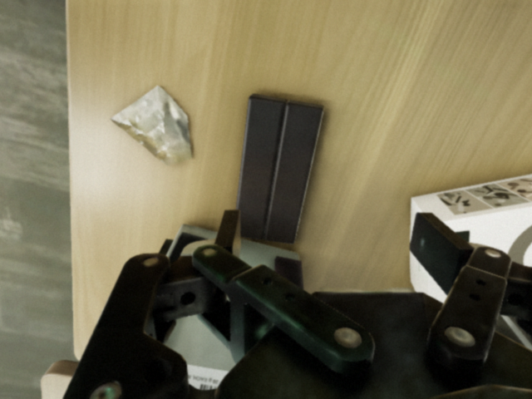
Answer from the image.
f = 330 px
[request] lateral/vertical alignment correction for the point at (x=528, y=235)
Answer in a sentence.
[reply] Slide 20.2 centimeters to the right and 6.4 centimeters down.
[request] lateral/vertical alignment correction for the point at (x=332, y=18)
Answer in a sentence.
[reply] Slide 2.7 centimeters to the right and 11.2 centimeters up.
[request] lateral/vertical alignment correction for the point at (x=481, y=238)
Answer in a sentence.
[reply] Slide 16.2 centimeters to the right and 6.7 centimeters down.
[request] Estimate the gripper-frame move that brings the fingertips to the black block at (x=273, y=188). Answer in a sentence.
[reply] The fingertips will meet the black block at (x=273, y=188) after a gripper-frame move of 2.2 centimeters to the left, 3.5 centimeters down and 14.6 centimeters forward.
